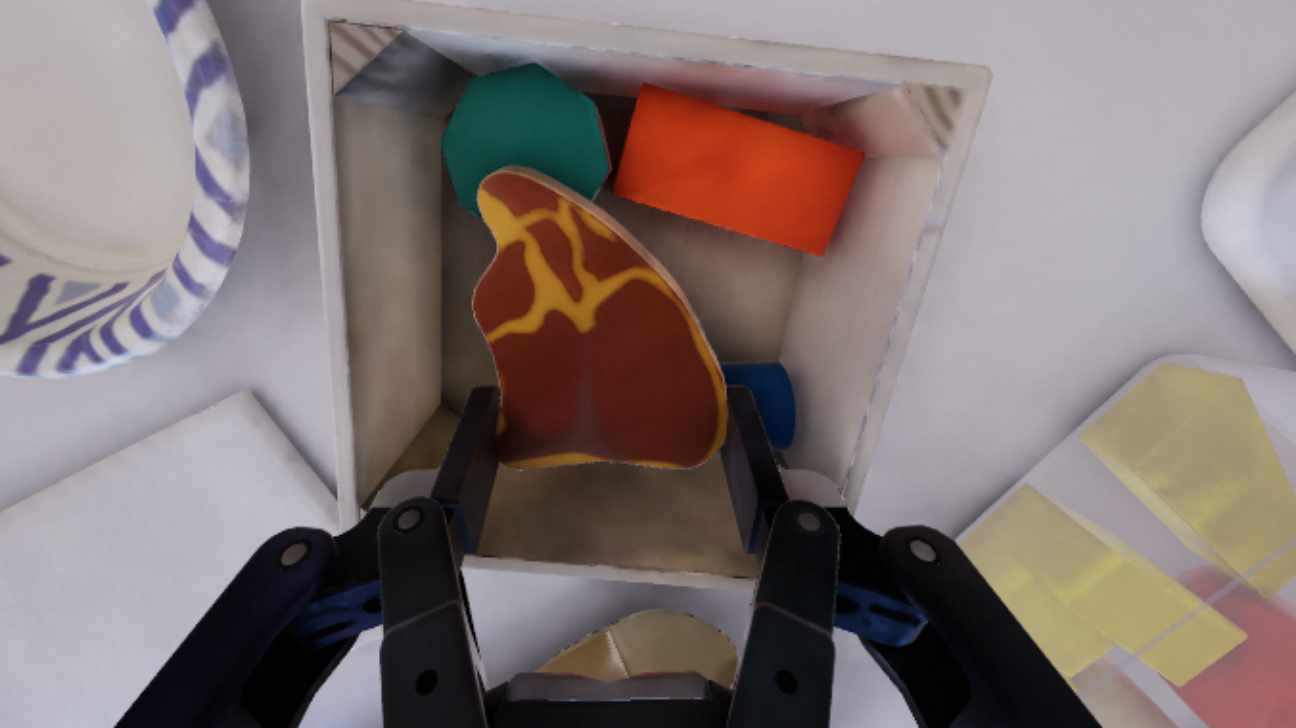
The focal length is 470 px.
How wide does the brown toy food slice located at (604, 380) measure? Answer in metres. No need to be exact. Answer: approximately 0.05 metres
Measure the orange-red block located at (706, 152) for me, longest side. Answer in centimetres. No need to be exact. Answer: approximately 6 centimetres
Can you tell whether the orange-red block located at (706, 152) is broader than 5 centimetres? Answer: nope
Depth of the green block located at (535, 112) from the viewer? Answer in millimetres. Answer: approximately 108 millimetres
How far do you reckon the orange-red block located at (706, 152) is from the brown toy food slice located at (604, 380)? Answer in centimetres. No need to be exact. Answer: approximately 6 centimetres
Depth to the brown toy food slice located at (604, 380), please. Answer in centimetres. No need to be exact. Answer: approximately 12 centimetres
